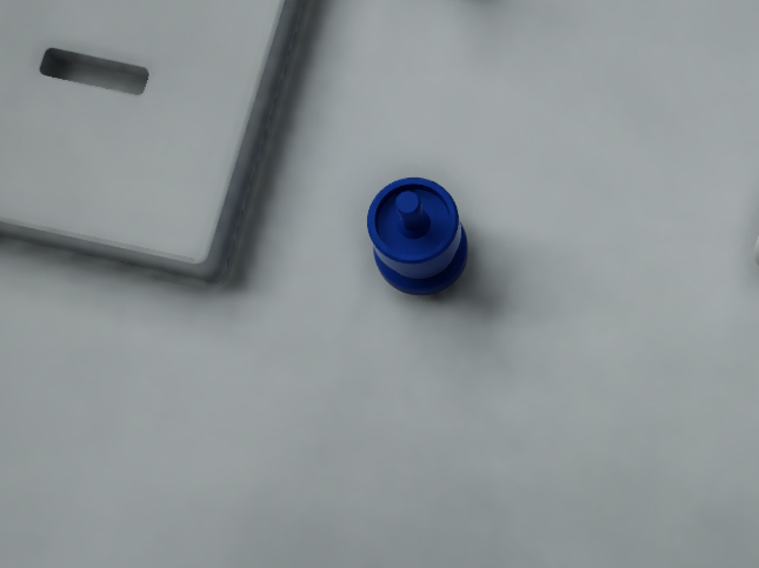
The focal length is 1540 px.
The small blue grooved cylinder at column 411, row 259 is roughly 14 mm across.
